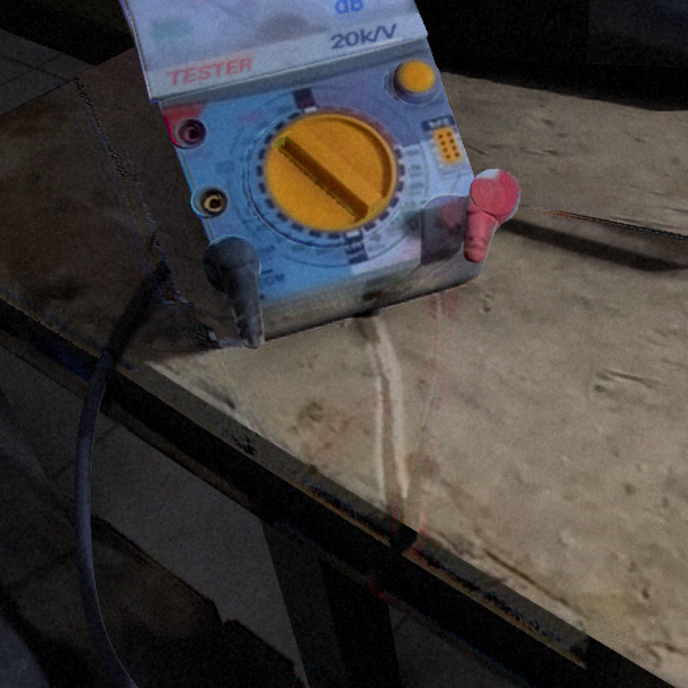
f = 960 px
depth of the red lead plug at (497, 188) 25.8 centimeters
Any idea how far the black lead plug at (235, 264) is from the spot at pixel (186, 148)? 5.0 centimeters
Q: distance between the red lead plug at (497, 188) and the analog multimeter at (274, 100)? 7.4 centimeters
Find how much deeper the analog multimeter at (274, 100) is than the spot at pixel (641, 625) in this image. 7.3 centimeters
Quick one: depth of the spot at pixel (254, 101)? 28.3 centimeters
